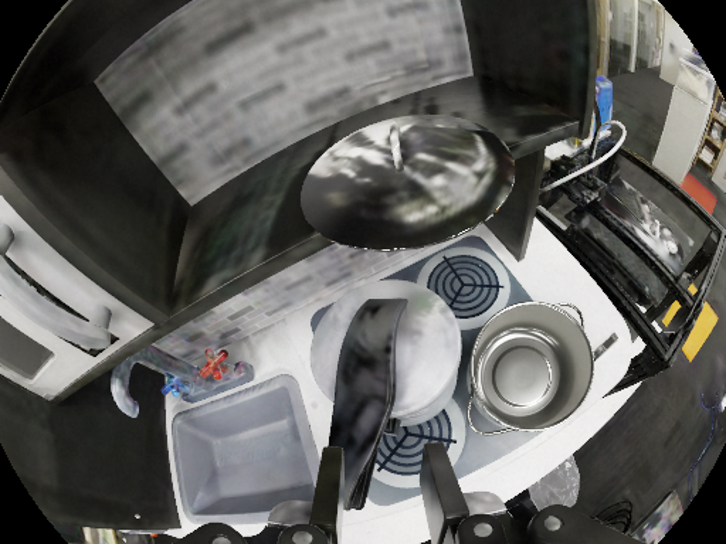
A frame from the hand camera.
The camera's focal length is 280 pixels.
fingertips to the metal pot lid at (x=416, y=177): 12.3 cm
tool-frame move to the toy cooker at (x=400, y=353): 2.1 cm to the right / 0.7 cm up / 11.4 cm forward
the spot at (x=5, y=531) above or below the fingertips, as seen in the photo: Below
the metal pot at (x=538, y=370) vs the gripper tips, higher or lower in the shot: Higher
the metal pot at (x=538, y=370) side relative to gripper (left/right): Right
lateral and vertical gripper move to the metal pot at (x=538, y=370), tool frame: 17.5 cm to the right / 3.7 cm down
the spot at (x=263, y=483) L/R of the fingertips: Left
